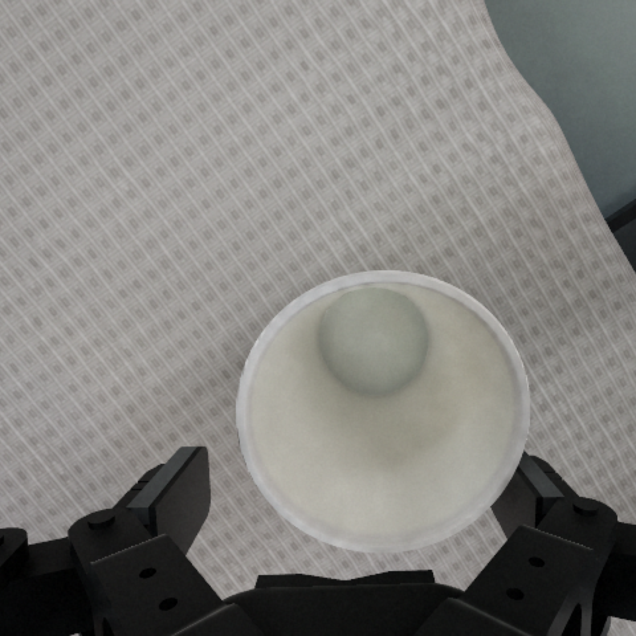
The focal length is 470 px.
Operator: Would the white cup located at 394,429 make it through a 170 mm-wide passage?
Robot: yes
